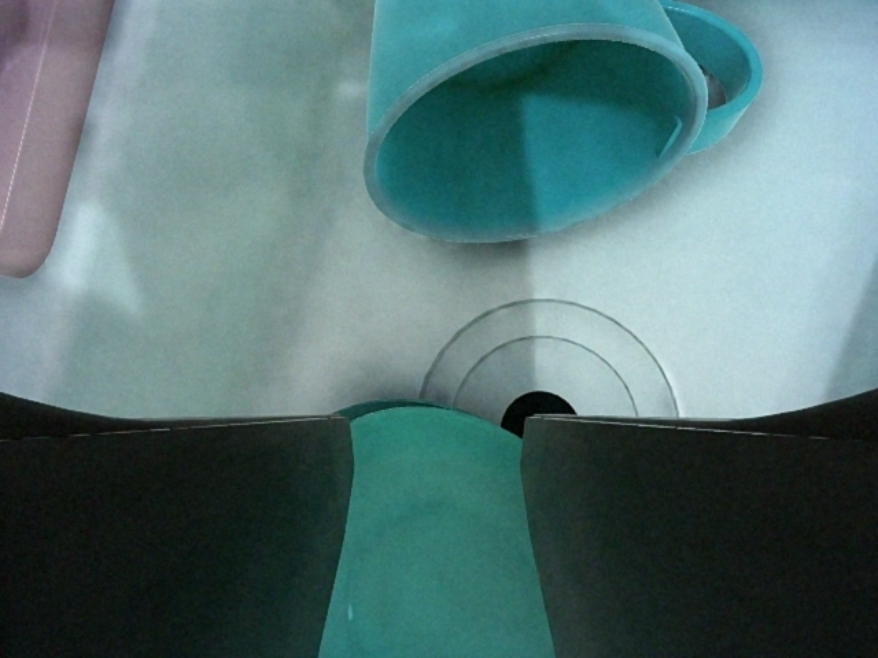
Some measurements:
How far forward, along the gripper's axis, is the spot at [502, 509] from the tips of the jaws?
About 1.4 centimetres.
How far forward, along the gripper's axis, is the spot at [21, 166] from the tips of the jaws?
About 3.8 centimetres.
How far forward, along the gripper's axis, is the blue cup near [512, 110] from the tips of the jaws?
About 7.1 centimetres.
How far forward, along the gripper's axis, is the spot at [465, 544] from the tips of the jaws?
About 1.3 centimetres.
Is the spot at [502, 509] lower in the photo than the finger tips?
Yes.
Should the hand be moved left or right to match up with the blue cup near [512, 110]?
Right!
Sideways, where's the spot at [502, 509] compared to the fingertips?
Around 1.4 centimetres to the right.
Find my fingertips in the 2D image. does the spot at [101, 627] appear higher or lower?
In the 2D image, the spot at [101, 627] appears lower than the fingertips.
